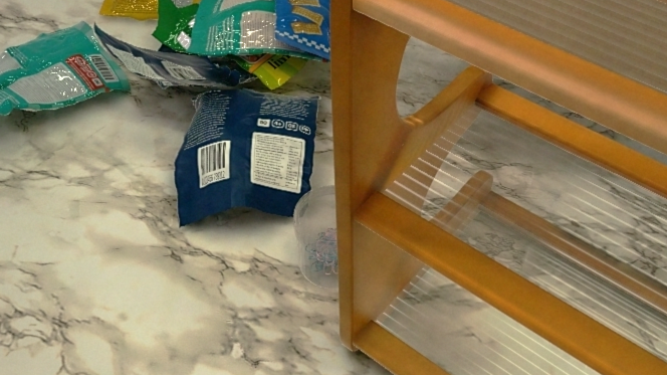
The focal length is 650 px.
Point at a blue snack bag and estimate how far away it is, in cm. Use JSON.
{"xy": [257, 156], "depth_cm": 53.4}
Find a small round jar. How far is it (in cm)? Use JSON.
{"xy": [319, 274], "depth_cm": 48.7}
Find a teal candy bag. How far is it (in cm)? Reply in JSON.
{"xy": [50, 74], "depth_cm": 62.1}
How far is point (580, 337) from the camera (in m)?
0.30
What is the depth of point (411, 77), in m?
0.69
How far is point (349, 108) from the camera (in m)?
0.29
